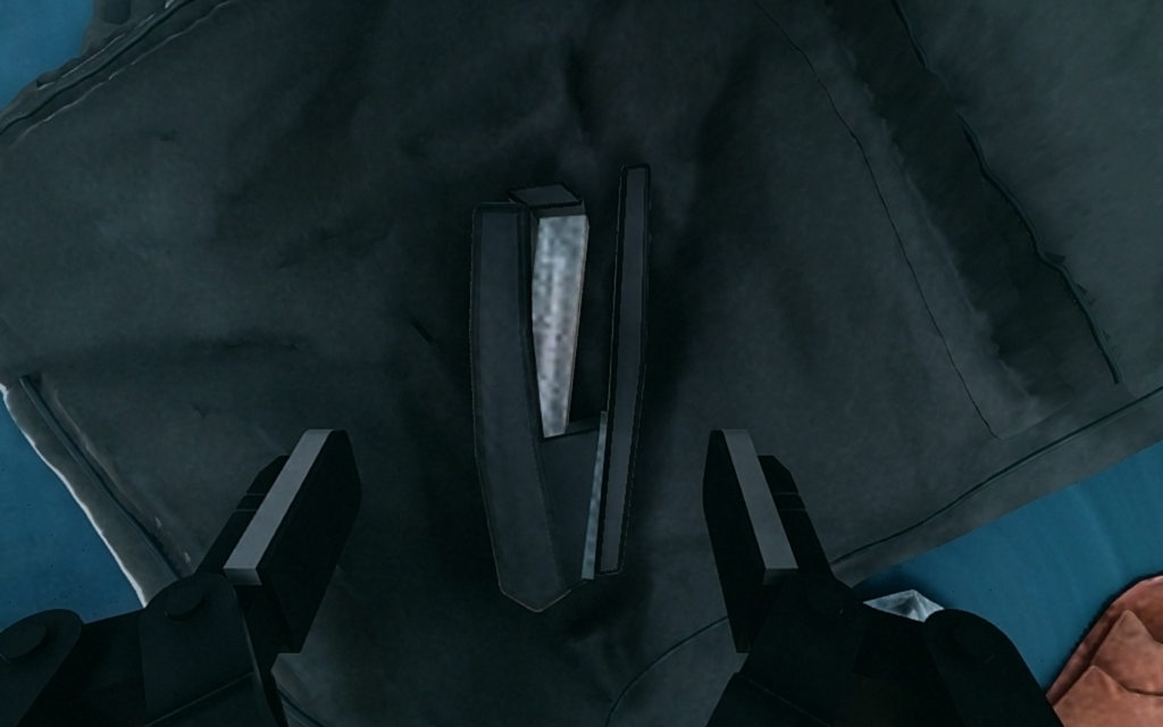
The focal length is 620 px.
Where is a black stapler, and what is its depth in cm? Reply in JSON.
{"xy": [547, 475], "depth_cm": 18.3}
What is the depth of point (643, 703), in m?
0.21
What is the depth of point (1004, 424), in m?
0.19
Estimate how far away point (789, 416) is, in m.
0.20
